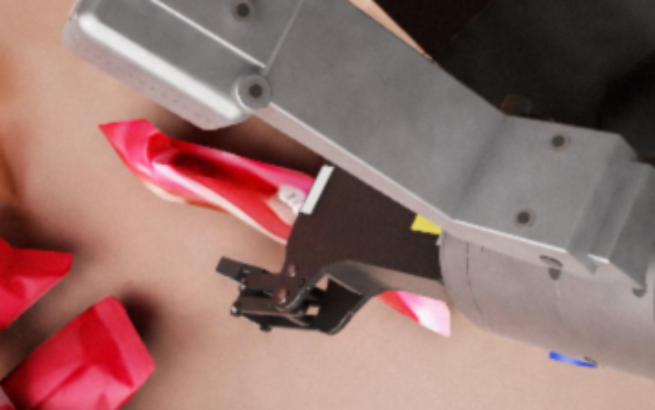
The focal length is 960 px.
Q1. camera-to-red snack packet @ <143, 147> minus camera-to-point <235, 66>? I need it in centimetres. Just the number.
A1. 19.5

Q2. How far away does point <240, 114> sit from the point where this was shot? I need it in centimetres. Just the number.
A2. 20.8

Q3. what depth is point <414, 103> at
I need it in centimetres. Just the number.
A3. 22.4

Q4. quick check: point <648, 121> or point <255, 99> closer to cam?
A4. point <255, 99>

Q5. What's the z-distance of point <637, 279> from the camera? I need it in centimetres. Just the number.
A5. 21.8

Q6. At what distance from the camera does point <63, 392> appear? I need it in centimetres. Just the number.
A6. 39.6

